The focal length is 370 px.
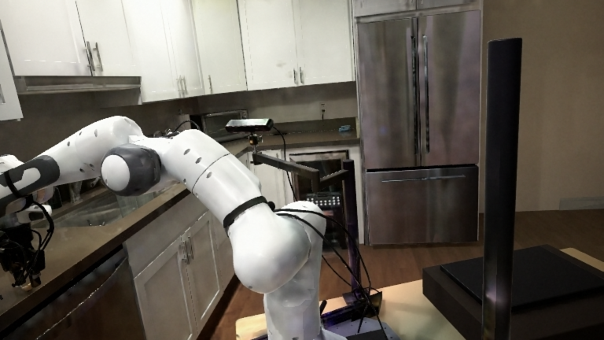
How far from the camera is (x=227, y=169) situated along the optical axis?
69.5 cm

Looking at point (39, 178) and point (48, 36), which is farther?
point (48, 36)

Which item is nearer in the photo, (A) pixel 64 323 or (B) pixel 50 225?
(B) pixel 50 225

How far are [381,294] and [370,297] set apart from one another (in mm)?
34

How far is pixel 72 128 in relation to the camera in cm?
202.6

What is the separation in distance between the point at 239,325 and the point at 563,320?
82.1 cm

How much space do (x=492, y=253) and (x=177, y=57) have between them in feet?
8.536

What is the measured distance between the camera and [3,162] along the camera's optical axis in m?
0.908

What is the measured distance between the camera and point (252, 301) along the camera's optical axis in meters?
2.495

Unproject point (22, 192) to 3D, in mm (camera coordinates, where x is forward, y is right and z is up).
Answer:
(790, -595, -48)

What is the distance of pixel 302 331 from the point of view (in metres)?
0.703

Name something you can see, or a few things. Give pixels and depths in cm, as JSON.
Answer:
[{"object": "cabinet door", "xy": [200, 279], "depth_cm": 209.0}]

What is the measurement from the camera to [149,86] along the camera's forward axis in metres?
2.256

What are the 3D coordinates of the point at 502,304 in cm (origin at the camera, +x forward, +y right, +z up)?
(41.6, 22.5, -15.0)

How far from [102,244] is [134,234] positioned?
0.578ft

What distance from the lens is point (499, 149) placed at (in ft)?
1.232

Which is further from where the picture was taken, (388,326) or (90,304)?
(90,304)

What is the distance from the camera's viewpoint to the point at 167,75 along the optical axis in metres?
2.482
